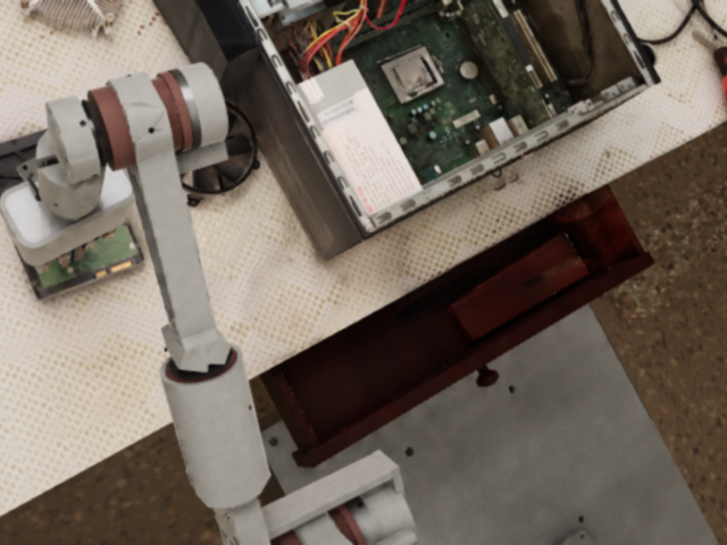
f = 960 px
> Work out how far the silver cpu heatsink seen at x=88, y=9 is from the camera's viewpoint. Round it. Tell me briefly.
That's 90 cm.
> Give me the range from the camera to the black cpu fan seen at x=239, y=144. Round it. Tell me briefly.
Maybe 91 cm.
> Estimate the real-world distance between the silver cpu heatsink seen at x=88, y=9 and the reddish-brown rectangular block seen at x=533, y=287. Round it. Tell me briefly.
I get 55 cm.
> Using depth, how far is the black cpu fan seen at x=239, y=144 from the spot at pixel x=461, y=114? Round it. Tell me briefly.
About 24 cm.
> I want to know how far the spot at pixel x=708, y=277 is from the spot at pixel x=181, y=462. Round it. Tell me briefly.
Straight line: 115 cm.
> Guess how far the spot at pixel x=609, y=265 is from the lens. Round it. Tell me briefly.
Somewhere near 112 cm.
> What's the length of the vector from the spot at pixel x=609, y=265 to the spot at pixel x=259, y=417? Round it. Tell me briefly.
About 78 cm.
